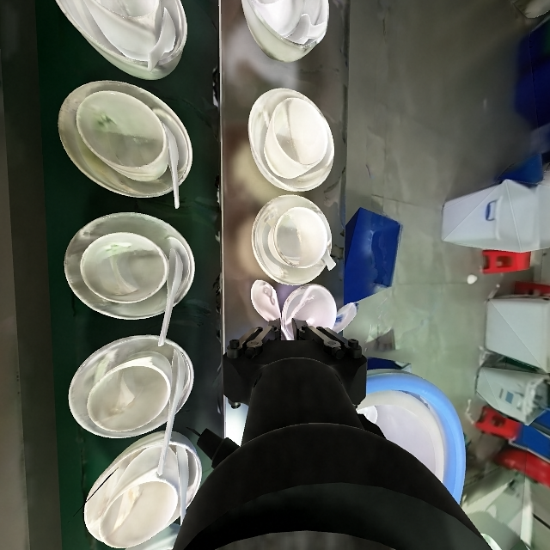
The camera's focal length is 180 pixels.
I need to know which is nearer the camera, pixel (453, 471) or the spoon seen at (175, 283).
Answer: spoon seen at (175, 283)
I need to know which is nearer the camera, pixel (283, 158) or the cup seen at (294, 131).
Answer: pixel (283, 158)
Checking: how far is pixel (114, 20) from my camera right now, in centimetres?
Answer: 16.9
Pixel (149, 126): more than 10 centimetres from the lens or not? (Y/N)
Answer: Y.
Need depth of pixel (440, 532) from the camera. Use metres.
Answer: 0.030
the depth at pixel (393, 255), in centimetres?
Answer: 130.8
